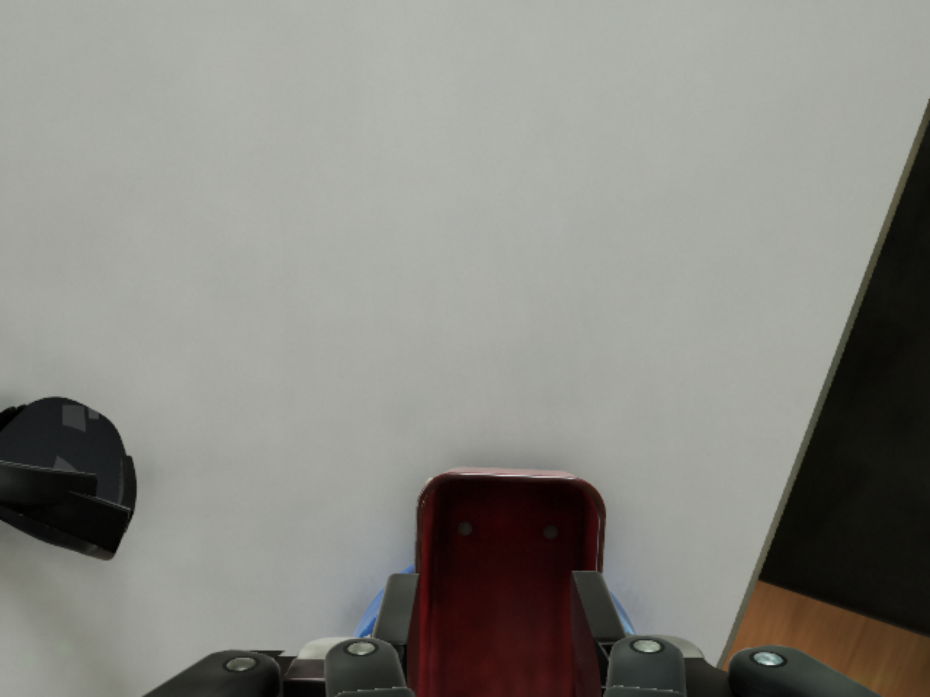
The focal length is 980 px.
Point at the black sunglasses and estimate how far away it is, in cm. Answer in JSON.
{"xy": [63, 447], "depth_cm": 30.0}
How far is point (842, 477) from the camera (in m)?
0.514
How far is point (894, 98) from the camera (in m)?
0.286
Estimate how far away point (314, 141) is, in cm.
29.2
